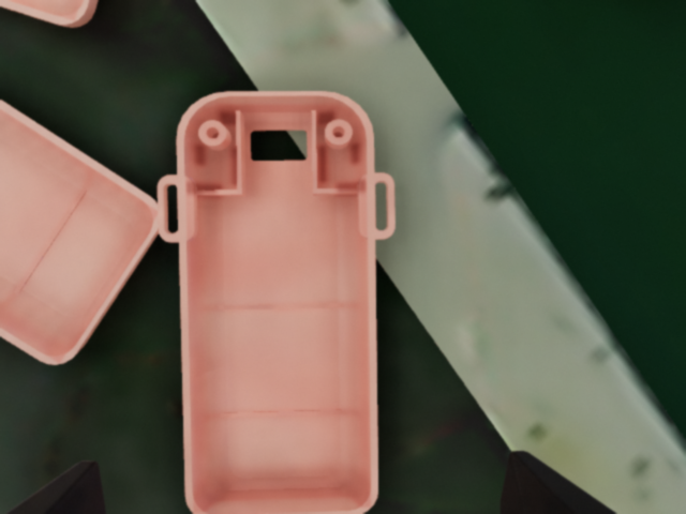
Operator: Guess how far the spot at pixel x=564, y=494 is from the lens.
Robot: 8.9cm
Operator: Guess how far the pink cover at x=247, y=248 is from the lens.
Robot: 14.0cm
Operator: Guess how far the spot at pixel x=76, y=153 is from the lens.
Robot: 12.9cm
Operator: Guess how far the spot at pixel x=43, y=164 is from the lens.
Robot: 13.7cm
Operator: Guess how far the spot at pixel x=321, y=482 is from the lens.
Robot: 14.2cm
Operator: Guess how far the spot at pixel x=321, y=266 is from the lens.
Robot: 14.0cm
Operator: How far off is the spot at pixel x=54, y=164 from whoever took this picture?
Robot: 13.7cm
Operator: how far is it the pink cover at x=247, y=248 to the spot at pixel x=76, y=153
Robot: 4.1cm
